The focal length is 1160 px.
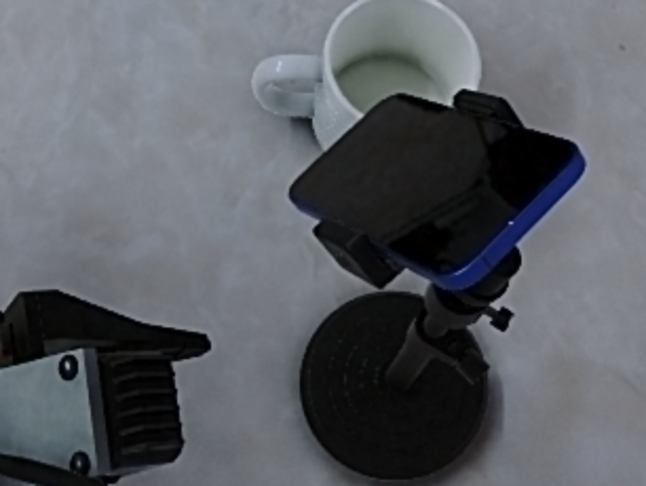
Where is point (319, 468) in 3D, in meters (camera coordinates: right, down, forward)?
(-0.001, 0.132, 0.698)

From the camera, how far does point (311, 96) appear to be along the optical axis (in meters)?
0.750

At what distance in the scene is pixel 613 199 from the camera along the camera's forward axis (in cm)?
76.9

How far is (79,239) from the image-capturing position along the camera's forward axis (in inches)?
28.72

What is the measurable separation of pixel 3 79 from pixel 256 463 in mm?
292

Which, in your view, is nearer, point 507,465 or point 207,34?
point 507,465

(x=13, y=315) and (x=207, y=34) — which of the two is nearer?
(x=13, y=315)

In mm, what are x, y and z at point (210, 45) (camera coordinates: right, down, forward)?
(-75, -131, 779)

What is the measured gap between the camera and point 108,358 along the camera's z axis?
37.4 centimetres

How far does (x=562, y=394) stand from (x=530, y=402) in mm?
21

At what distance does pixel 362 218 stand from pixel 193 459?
284 millimetres

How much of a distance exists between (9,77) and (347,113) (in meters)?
0.228

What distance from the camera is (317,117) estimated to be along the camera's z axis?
74.1 cm

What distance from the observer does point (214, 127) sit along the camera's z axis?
76.0 cm

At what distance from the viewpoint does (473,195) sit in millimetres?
425

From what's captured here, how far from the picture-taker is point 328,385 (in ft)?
2.281

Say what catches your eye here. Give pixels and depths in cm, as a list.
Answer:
- blue phone (465, 214): 41.9 cm
- tall black phone stand (385, 358): 70.1 cm
